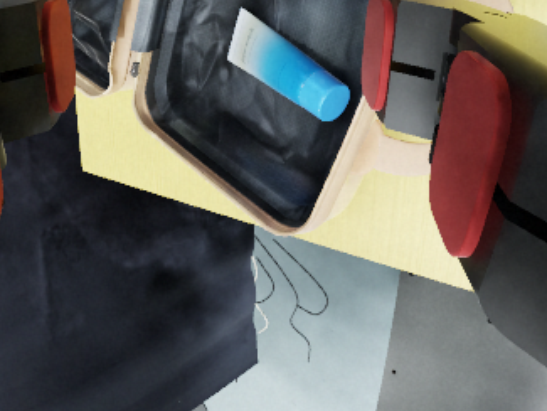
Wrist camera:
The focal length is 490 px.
Check if the point at x=488, y=298 is closer to camera than the point at x=389, y=315. Answer yes or no. Yes.
Is the point at x=500, y=213 in excess of 0.2 meters from the lens? Answer yes or no. No.
How far into the scene is the point at x=83, y=196, counting from the camera? A rough figure will do. Use a full sentence. The point at x=83, y=196 appears at a camera distance of 1.01 meters.
Between the point at x=150, y=174 and the point at x=334, y=221, which is nearer the lens? Use a full sentence. Between the point at x=334, y=221 and the point at x=150, y=174, the one closer to the camera is the point at x=334, y=221.
